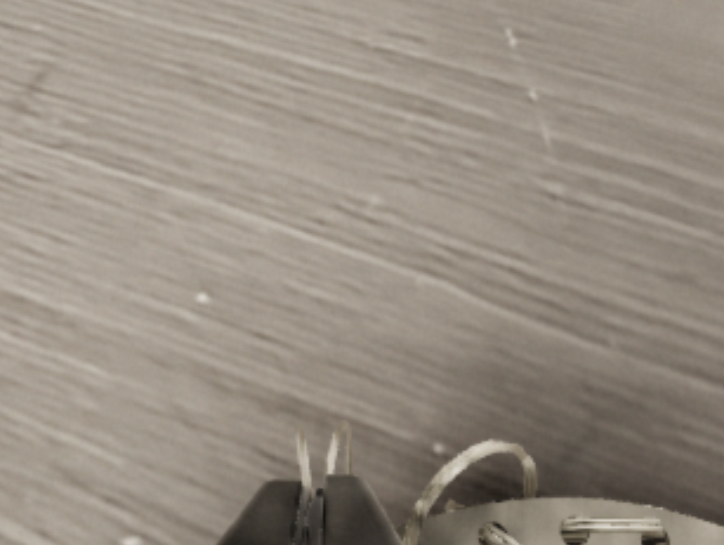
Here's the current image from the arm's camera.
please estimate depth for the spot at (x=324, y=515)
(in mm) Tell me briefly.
From the viewpoint of this photo, the spot at (x=324, y=515) is 66mm away.
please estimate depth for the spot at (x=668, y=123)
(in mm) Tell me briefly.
From the viewpoint of this photo, the spot at (x=668, y=123) is 166mm away.
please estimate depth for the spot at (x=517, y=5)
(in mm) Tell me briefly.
From the viewpoint of this photo, the spot at (x=517, y=5) is 182mm away.
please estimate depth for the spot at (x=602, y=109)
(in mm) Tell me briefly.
From the viewpoint of this photo, the spot at (x=602, y=109) is 167mm away.
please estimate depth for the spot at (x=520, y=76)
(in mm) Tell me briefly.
From the viewpoint of this photo, the spot at (x=520, y=76) is 171mm away.
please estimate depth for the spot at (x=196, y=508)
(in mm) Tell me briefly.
From the viewpoint of this photo, the spot at (x=196, y=508) is 123mm away.
